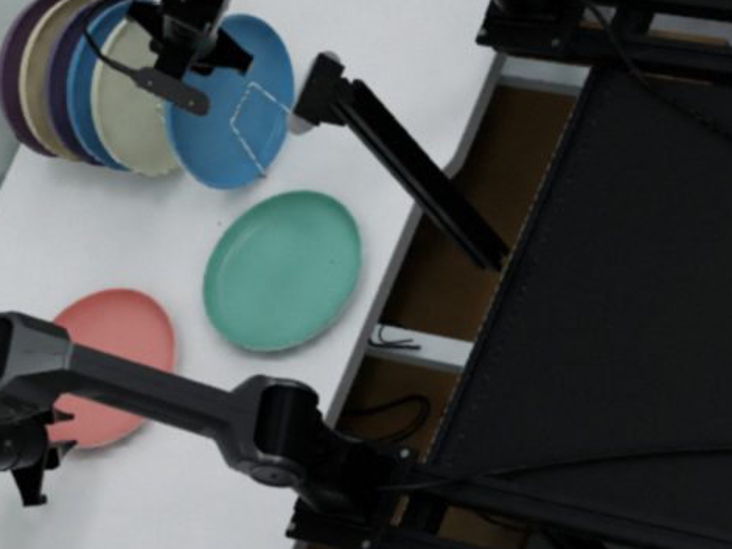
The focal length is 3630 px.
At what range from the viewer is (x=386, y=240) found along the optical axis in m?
4.00

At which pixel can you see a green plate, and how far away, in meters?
(258,291), 4.040 meters

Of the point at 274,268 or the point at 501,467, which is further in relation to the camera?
the point at 274,268

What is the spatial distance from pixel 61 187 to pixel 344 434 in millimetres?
665

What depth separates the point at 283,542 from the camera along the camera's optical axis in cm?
386.8

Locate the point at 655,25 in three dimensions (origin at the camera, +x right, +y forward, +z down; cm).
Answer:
(39.2, 494.6, -33.7)

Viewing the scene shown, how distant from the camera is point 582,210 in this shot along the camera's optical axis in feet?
12.44

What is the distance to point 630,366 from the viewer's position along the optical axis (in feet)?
12.04

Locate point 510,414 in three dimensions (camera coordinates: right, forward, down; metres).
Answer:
(0.147, 3.709, 0.143)

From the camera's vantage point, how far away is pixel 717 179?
3.73m

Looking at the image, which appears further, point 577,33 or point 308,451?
point 577,33

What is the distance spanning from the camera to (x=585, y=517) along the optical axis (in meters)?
3.59

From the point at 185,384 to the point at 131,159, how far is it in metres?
0.62

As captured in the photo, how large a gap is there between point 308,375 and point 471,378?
0.26 metres

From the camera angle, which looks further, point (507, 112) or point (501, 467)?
point (507, 112)

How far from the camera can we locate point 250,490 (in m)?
3.92

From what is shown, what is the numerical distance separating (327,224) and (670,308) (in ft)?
1.67

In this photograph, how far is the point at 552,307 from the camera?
3.75m
